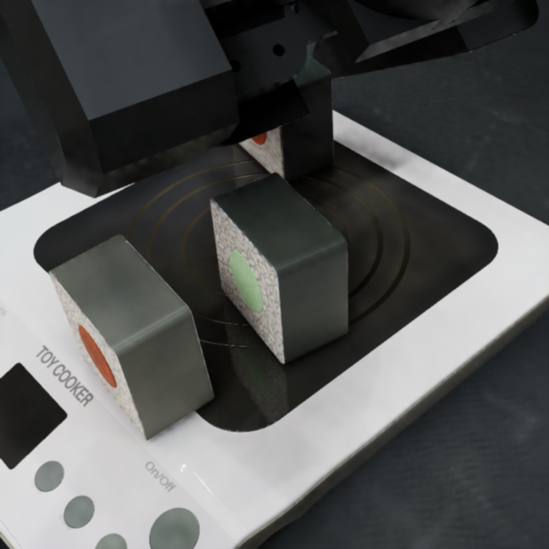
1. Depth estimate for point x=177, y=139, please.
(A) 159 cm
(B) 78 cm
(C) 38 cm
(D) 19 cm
(D)
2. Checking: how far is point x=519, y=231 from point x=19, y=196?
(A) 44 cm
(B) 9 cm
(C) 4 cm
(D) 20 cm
(D)
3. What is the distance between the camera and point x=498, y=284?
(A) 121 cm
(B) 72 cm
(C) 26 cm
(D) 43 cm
(C)
